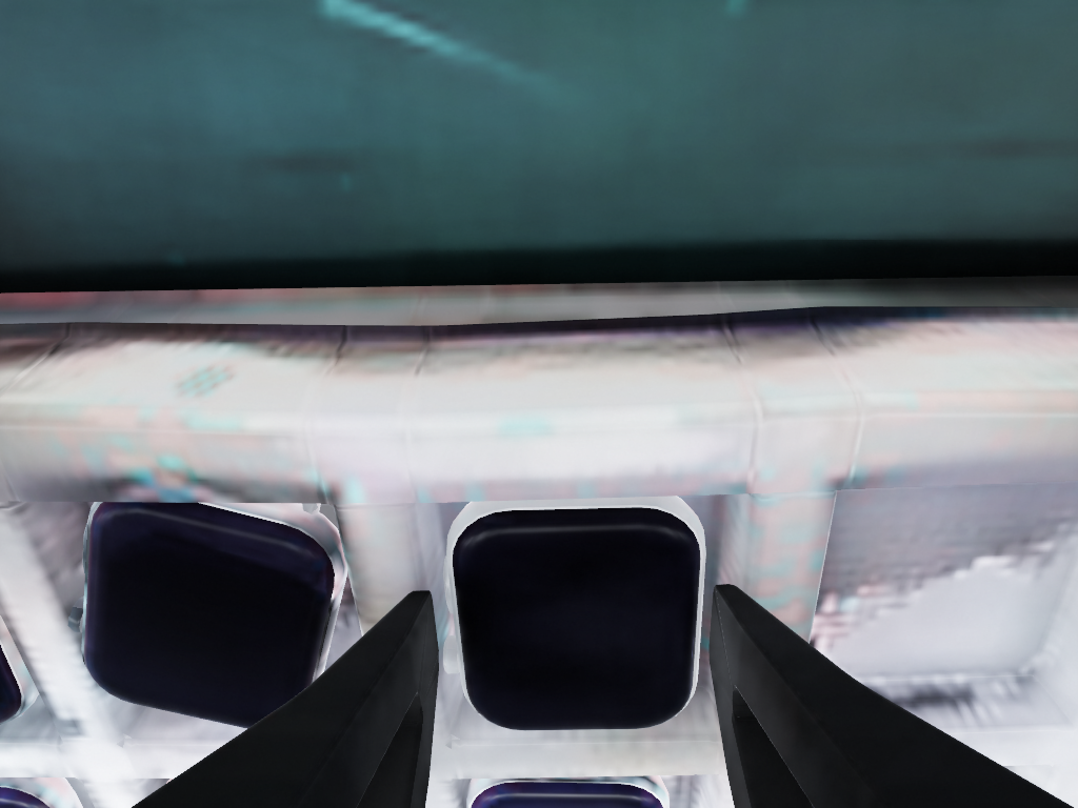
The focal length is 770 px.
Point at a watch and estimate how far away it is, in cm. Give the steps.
Pixel: (592, 603)
Endpoints: (453, 615), (701, 611)
Span in pixels = sqrt((701 - 453)**2 + (615 - 611)**2) = 248 px
Physical span ~ 3.7 cm
Distance = focal length * physical span / span in pixels = 770 * 3.7 / 248 = 11.5 cm
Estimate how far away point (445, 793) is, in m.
0.135
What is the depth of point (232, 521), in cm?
10.9
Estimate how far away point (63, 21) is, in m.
0.130
